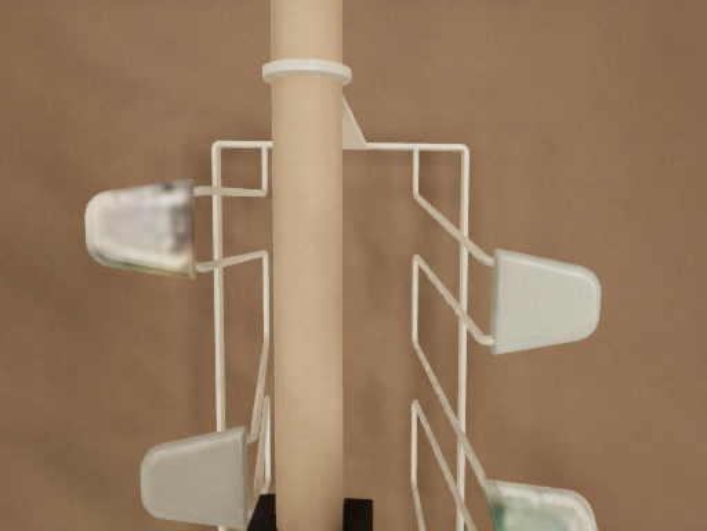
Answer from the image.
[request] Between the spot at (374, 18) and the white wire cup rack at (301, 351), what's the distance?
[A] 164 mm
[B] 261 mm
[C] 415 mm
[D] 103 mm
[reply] B
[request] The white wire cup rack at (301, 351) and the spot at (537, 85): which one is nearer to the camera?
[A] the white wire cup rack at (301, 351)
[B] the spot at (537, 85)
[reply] A
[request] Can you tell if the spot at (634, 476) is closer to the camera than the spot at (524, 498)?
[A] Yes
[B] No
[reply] B
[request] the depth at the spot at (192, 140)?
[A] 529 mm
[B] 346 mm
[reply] B
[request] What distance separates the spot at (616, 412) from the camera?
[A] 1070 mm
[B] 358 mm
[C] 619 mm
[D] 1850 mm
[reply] B
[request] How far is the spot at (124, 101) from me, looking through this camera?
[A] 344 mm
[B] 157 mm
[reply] A
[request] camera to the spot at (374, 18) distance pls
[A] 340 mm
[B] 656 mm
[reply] A
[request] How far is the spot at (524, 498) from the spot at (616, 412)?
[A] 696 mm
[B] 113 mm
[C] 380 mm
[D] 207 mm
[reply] D
